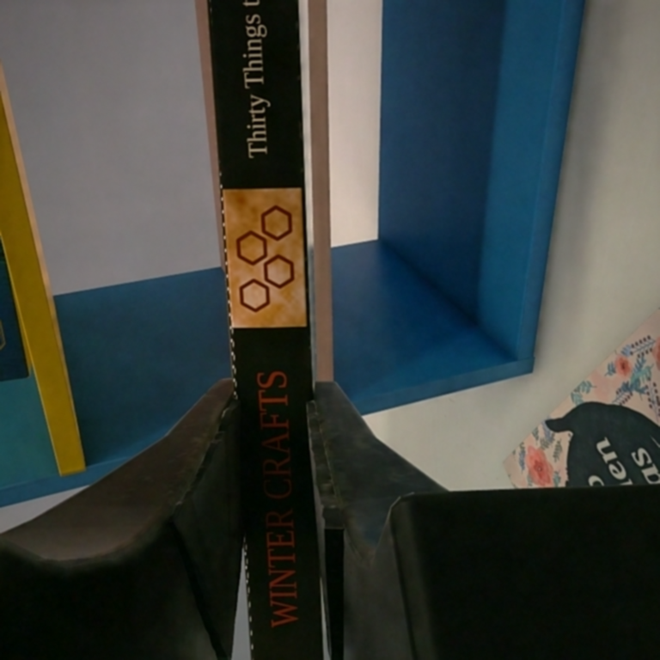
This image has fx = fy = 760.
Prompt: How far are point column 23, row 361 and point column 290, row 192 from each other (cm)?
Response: 28.6 cm.

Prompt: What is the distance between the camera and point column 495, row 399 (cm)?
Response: 52.0 cm.

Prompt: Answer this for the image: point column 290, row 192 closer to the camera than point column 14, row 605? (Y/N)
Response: N.

